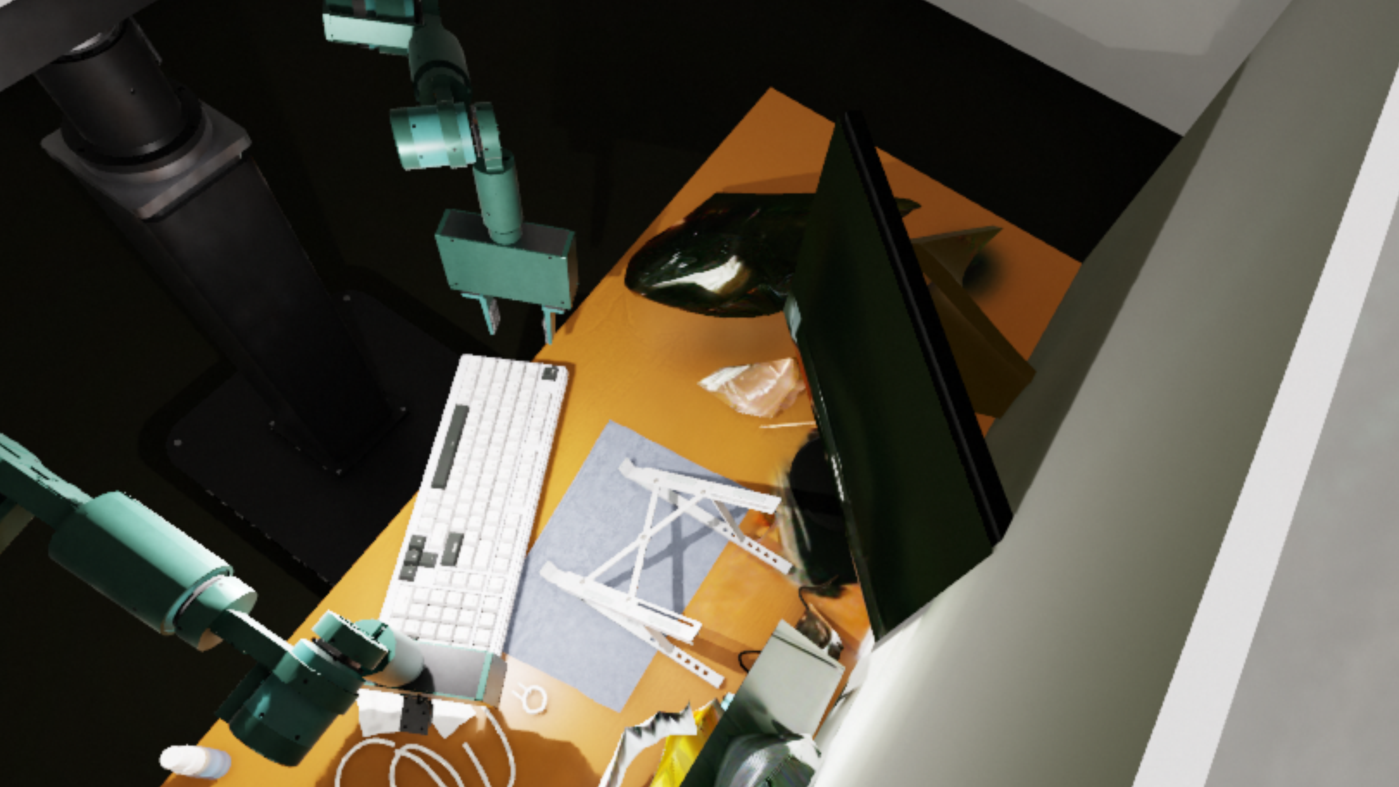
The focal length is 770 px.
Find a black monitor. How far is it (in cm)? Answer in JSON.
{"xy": [913, 506], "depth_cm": 75.2}
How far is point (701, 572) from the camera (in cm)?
97.9
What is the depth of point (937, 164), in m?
2.37
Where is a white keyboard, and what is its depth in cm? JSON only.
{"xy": [480, 477], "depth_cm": 97.7}
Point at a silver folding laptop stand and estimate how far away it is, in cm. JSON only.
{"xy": [635, 618], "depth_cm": 84.6}
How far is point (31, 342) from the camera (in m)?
1.83
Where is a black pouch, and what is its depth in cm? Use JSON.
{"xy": [754, 779], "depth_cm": 72.4}
